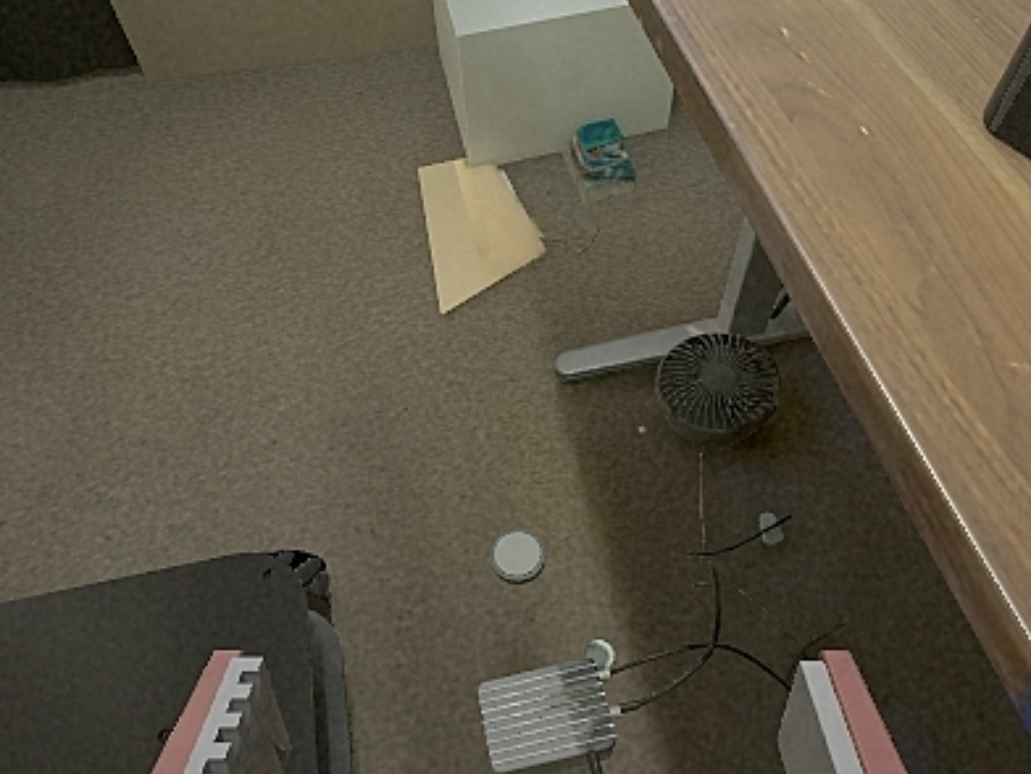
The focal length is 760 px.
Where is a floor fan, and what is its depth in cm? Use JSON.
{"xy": [698, 377], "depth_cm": 128.0}
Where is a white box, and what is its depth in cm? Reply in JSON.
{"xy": [493, 46], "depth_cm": 150.3}
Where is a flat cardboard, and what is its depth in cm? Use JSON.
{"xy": [469, 201], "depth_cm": 164.8}
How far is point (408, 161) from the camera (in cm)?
174.2
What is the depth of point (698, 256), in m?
1.564
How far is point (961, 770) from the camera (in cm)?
100.7
